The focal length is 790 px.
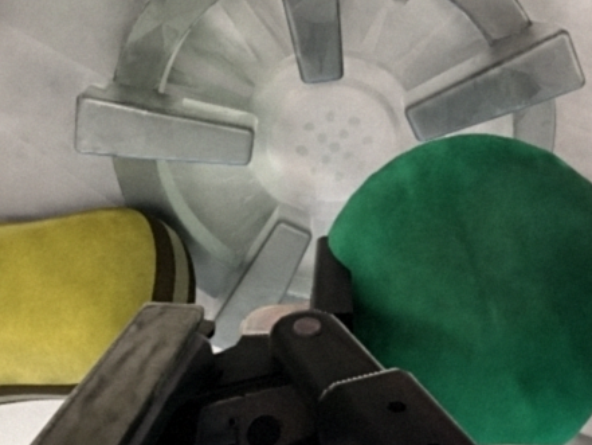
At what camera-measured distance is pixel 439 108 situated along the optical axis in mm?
210

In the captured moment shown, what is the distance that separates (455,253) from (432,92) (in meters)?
0.085

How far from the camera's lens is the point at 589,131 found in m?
0.237

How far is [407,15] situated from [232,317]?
0.103 metres

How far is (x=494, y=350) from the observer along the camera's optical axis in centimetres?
13.0

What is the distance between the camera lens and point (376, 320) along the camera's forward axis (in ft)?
0.460

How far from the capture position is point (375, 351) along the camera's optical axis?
14.0cm

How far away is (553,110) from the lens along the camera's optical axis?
0.222 meters

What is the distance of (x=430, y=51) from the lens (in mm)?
223

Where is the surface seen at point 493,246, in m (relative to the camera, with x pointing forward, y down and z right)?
(0.135, 0.004, 0.035)

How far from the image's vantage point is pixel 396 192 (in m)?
0.149

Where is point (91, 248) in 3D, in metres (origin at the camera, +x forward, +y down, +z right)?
(0.209, 0.006, -0.053)

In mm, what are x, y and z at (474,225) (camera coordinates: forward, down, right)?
(138, 0, 32)

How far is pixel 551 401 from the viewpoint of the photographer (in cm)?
13.3
